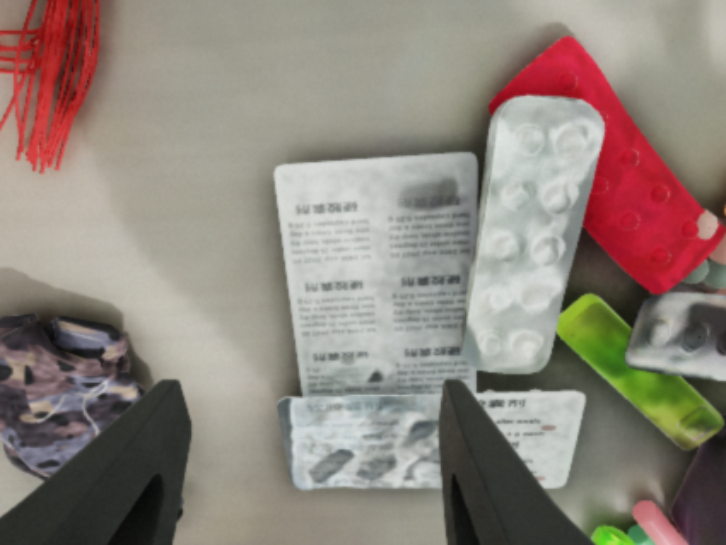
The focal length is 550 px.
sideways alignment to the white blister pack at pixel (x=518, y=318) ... right: 0.058 m
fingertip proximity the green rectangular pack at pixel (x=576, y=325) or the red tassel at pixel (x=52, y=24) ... the green rectangular pack
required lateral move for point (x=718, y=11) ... right
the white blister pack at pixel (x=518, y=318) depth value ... 0.171 m
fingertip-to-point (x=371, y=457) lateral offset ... right: 0.012 m
